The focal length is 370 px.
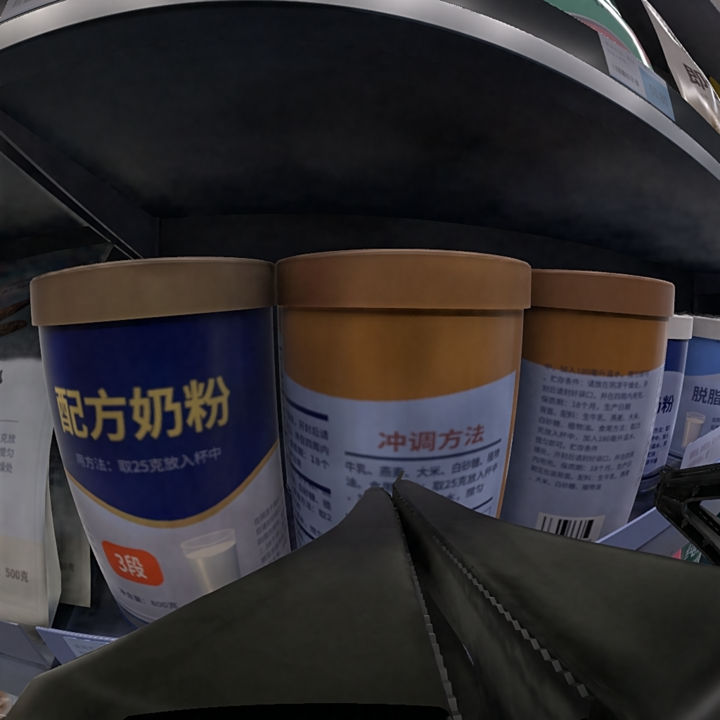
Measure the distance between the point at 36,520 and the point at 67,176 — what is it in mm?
201

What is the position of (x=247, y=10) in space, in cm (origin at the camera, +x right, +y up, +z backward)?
(-3.4, 10.6, -7.2)

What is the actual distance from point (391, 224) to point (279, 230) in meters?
0.14

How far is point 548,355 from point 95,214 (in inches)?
12.66

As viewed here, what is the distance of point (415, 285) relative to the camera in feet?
0.41

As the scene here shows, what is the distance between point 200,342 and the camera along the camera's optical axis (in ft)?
0.43

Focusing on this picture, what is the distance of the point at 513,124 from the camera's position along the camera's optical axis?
16.2 centimetres

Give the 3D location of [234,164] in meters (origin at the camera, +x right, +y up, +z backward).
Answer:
(-0.092, 0.142, -0.233)

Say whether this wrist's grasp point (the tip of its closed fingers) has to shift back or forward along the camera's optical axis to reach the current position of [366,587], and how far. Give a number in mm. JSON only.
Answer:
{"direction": "back", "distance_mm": 54}

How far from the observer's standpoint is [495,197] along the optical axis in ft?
1.06

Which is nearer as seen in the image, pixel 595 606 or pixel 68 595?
pixel 595 606

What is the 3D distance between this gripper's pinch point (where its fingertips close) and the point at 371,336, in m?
0.07

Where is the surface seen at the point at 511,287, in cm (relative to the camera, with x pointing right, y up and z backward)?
(6.0, 2.9, -13.7)

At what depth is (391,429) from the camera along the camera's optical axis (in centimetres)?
13.9

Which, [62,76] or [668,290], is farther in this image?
[668,290]

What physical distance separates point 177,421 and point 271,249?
1.103ft

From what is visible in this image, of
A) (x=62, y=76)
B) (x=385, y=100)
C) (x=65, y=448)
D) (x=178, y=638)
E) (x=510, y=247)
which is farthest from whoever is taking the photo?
(x=510, y=247)

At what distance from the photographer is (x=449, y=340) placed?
133mm

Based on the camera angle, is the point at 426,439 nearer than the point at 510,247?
Yes

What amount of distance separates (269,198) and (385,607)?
1.245ft

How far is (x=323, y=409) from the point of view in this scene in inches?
5.88

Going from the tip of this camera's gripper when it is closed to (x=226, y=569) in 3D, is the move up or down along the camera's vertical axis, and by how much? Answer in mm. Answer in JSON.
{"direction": "down", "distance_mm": 66}

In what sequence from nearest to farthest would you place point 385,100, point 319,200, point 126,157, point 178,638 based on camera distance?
point 178,638 → point 385,100 → point 126,157 → point 319,200

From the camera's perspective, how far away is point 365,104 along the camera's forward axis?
154 mm

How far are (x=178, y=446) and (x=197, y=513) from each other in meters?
0.03

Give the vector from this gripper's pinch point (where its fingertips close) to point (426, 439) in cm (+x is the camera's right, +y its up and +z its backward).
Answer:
(1.9, 0.2, -6.1)

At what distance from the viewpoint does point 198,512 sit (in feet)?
0.45
